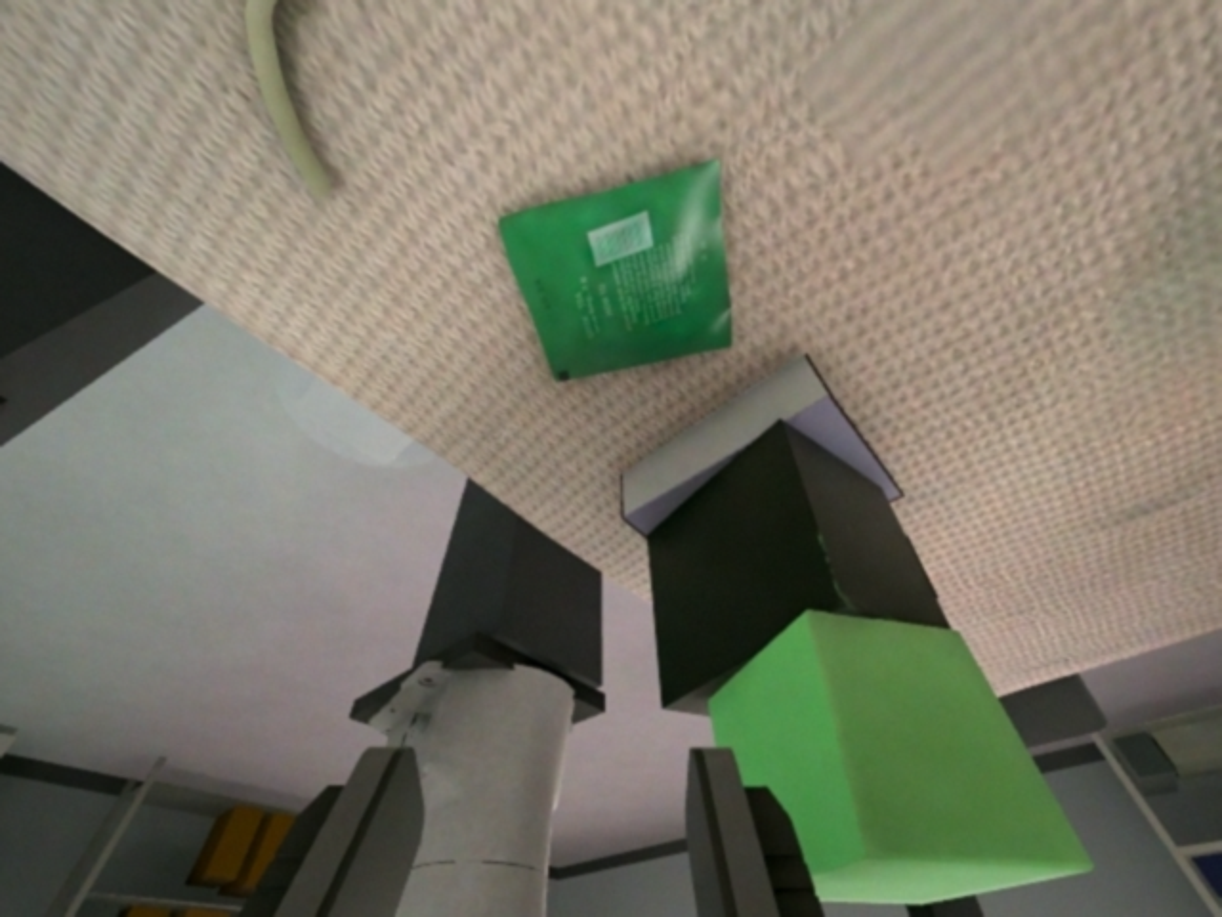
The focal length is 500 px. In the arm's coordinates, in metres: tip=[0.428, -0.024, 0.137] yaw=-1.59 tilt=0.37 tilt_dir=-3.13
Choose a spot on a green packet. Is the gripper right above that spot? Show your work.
Green packet: pixel (587, 258)
Spot straight below the gripper: (583, 304)
Gap right in the image ≈ 0.004 m
Gap up in the image ≈ 0.021 m
Image right, in the arm's axes = (cos(yaw), sin(yaw)) = (cos(-1.59), sin(-1.59)) = (-0.019, -1.000)
Image up, in the arm's axes = (-sin(yaw), cos(yaw)) = (1.000, -0.019)
Move = gap right × image right + gap up × image up = 0.004 × (-0.019, -1.000) + 0.021 × (1.000, -0.019) = (0.021, -0.004) m
Target = tip + move = (0.428, -0.024) + (0.021, -0.004) = (0.449, -0.028) m
Length of the move = √(0.021² + (-0.004)²) = 0.021 m
Lined up (within 0.02 m)? 0.021 ≥ 0.02, so no
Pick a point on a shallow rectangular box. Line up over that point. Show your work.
Shallow rectangular box: pixel (661, 478)
Spot straight below the gripper: (583, 304)
Gap right in the image ≈ 0.042 m
Gap up in the image ≈ -0.096 m
Image right, in the arm's axes = (cos(yaw), sin(yaw)) = (cos(-1.59), sin(-1.59)) = (-0.019, -1.000)
Image up, in the arm's axes = (-sin(yaw), cos(yaw)) = (1.000, -0.019)
Move = gap right × image right + gap up × image up = 0.042 × (-0.019, -1.000) + (-0.096) × (1.000, -0.019) = (-0.097, -0.040) m
Target = tip + move = (0.428, -0.024) + (-0.097, -0.040) = (0.331, -0.064) m
Length of the move = √((-0.097)² + (-0.040)²) = 0.105 m
Lined up before moving (within 0.02 m)? 0.105 ≥ 0.02, so no
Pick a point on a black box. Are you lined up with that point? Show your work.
Black box: pixel (839, 524)
Spot straight below the gripper: (583, 304)
Gap right in the image ≈ 0.106 m
Gap up in the image ≈ -0.056 m
Image right, in the arm's axes = (cos(yaw), sin(yaw)) = (cos(-1.59), sin(-1.59)) = (-0.019, -1.000)
Image up, in the arm's axes = (-sin(yaw), cos(yaw)) = (1.000, -0.019)
Move = gap right × image right + gap up × image up = 0.106 × (-0.019, -1.000) + (-0.056) × (1.000, -0.019) = (-0.058, -0.105) m
Target = tip + move = (0.428, -0.024) + (-0.058, -0.105) = (0.370, -0.129) m
Length of the move = √((-0.058)² + (-0.105)²) = 0.120 m
Lined up (within 0.02 m)? 0.120 ≥ 0.02, so no
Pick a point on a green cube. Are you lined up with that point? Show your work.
Green cube: pixel (894, 746)
Spot straight below the gripper: (583, 304)
Gap right in the image ≈ 0.093 m
Gap up in the image ≈ -0.059 m
Image right, in the arm's axes = (cos(yaw), sin(yaw)) = (cos(-1.59), sin(-1.59)) = (-0.019, -1.000)
Image up, in the arm's axes = (-sin(yaw), cos(yaw)) = (1.000, -0.019)
Move = gap right × image right + gap up × image up = 0.093 × (-0.019, -1.000) + (-0.059) × (1.000, -0.019) = (-0.061, -0.092) m
Target = tip + move = (0.428, -0.024) + (-0.061, -0.092) = (0.367, -0.116) m
Length of the move = √((-0.061)² + (-0.092)²) = 0.110 m
Lined up (within 0.02 m)? 0.110 ≥ 0.02, so no
